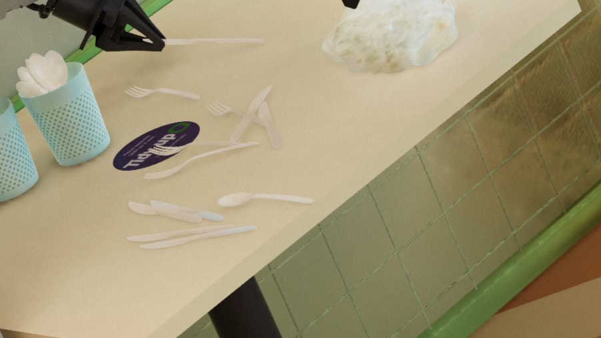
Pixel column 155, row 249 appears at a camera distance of 3.62 m.
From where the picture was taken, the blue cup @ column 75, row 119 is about 3.94 m away.
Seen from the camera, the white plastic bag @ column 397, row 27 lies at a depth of 3.82 m.
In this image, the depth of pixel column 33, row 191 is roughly 3.95 m.
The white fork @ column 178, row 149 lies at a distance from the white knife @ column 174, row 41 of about 0.29 m.
